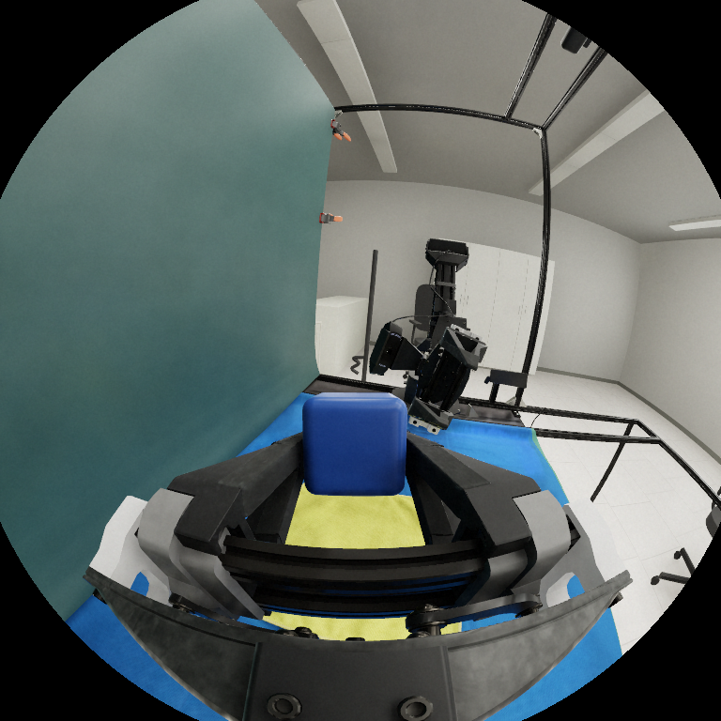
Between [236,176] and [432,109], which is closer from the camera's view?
[236,176]

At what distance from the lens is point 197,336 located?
400 mm

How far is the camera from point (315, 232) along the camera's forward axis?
2.575 feet

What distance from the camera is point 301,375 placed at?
0.836 metres

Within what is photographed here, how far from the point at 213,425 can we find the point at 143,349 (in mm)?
218

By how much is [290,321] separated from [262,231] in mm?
275

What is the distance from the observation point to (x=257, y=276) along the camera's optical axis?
1.778ft

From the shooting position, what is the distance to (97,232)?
0.589 feet

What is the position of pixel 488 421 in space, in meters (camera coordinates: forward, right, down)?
(0.758, 0.393, 0.186)

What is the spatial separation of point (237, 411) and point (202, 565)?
1.765 ft

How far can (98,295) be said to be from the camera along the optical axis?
0.671 ft

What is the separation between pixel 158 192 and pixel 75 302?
183 mm

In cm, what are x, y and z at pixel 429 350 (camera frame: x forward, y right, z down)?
(43.9, 11.4, -1.6)

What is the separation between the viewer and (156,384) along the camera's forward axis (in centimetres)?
32.0

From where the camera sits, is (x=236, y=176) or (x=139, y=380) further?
(x=236, y=176)

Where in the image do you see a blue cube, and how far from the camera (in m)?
(360,445), 0.110 m

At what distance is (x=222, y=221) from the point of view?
39.6 cm
